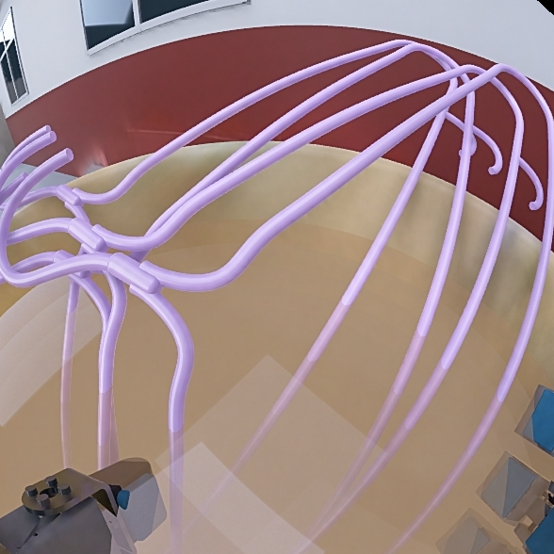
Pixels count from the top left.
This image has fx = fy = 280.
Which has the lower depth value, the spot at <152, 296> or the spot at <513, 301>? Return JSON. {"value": "spot at <152, 296>"}
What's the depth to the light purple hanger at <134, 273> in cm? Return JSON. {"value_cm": 8.0}
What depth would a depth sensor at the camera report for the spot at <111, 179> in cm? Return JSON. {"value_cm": 13.5}
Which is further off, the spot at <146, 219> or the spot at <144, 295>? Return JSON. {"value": "spot at <146, 219>"}
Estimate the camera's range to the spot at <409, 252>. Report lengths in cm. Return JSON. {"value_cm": 14.2}
